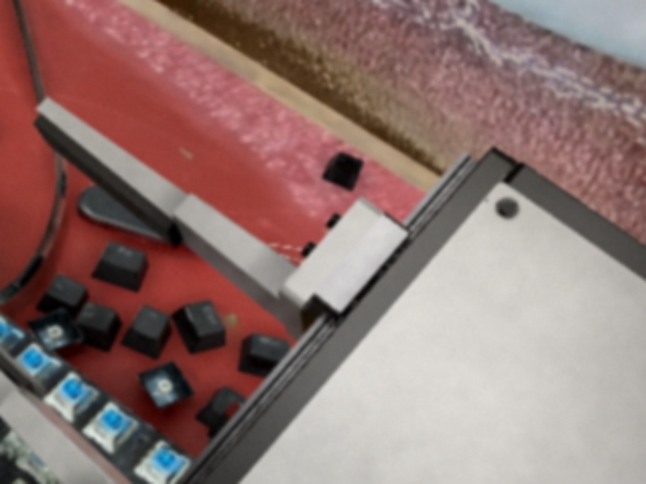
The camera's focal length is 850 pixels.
1. Of the two, the spot at (541, 446) and the spot at (271, 348), which is closest to the camera?
spot at (541, 446)
2. Depth estimate for the spot at (372, 275), please. In mm, please. Just the number.
174
3. please estimate depth for the spot at (395, 226)
In mm, please. Just the number.
178
